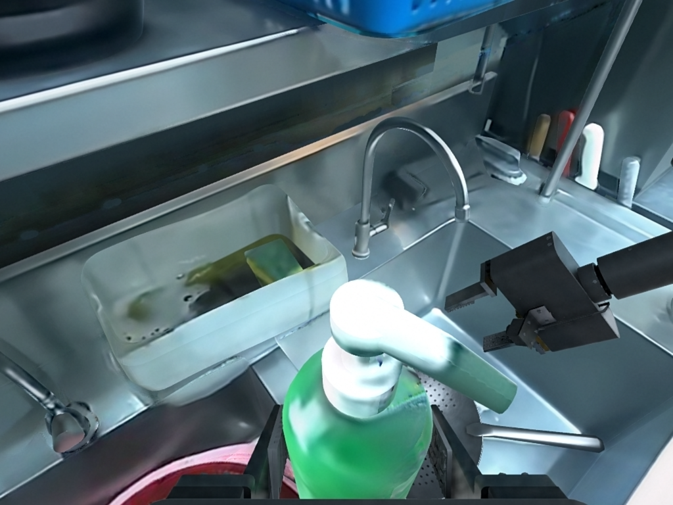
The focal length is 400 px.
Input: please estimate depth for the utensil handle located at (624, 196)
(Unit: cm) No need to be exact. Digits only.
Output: 80
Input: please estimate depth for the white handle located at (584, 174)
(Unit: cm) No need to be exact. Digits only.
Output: 84
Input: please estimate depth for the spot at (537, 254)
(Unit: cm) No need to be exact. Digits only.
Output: 42
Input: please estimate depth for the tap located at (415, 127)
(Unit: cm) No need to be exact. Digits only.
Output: 50
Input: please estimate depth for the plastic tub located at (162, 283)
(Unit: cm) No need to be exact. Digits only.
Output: 63
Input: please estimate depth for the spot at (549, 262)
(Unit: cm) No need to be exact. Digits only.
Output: 41
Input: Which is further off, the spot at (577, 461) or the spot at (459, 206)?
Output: spot at (577, 461)
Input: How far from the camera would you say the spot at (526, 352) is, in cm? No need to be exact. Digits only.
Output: 85
